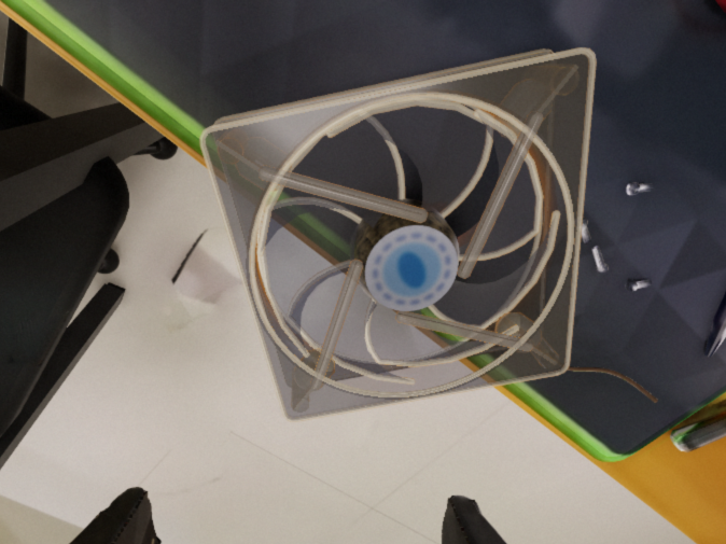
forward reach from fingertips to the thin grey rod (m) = 0.118
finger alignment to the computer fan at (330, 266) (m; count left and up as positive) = [-0.007, 0.012]
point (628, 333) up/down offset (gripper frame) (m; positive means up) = -0.033
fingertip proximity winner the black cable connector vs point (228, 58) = point (228, 58)
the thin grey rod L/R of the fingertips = right
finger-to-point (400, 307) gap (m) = 0.095
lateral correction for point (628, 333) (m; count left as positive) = -0.147
